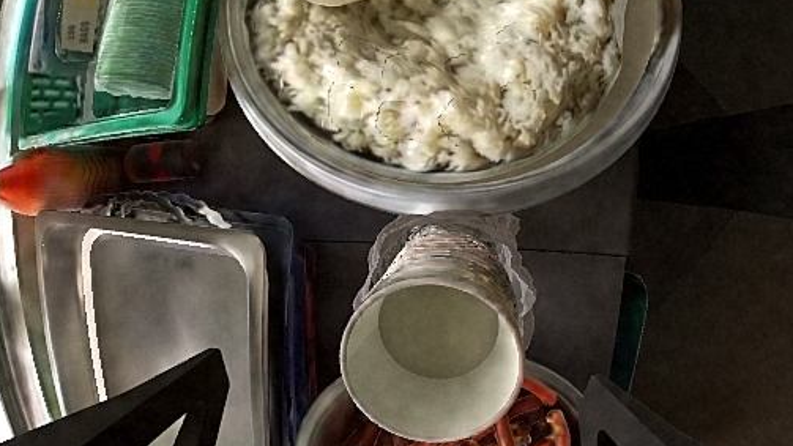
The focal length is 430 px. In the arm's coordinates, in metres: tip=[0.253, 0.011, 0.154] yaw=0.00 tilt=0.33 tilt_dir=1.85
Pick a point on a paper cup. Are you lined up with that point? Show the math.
Paper cup: at (439, 371)
Going straight down, the gripper lands at: (437, 274)
Offset right in the picture ≈ 0.005 m
Offset up in the picture ≈ -0.060 m
Picture right, in the arm's axes = (cos(yaw), sin(yaw)) = (cos(0.00), sin(0.00)) = (1.000, 0.000)
Picture up, in the arm's axes = (-sin(yaw), cos(yaw)) = (0.000, 1.000)
Move = offset right × picture right + offset up × picture up = 0.005 × (1.000, 0.000) + (-0.060) × (0.000, 1.000) = (0.005, -0.060) m
Target = tip + move = (0.253, 0.011) + (0.005, -0.060) = (0.258, -0.049) m
Distance to move = √(0.005² + (-0.060)²) = 0.060 m
Lined up (within 0.02 m)? 0.060 ≥ 0.02, so no
